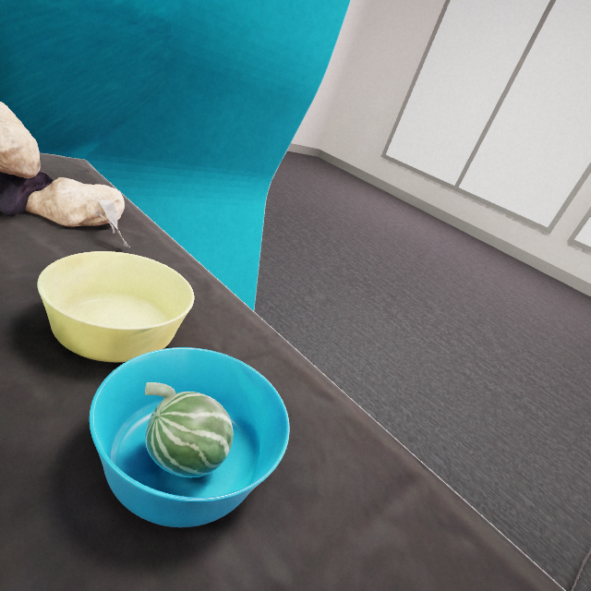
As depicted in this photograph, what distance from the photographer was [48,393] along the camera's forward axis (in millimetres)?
277

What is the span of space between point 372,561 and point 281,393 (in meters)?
0.14

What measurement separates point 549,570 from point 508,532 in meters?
0.11

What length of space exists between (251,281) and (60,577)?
100.8cm

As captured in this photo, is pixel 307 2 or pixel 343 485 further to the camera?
pixel 307 2

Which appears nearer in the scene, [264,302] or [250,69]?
[250,69]

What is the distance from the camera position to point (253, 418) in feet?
0.95

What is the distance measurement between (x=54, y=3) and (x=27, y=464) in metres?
0.62

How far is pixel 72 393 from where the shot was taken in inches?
11.15

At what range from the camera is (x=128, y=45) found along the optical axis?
0.65m

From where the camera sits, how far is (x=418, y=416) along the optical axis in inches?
51.82

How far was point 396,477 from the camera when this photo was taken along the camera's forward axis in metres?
0.31

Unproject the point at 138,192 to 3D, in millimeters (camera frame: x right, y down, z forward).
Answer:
(-336, -219, 856)

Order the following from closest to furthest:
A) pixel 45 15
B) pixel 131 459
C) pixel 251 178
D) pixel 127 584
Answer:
pixel 127 584 → pixel 131 459 → pixel 45 15 → pixel 251 178

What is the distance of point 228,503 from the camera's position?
0.22m

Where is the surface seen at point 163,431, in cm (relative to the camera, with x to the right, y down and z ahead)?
(-7.4, 7.6, 22.5)

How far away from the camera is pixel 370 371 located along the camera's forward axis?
1447 millimetres

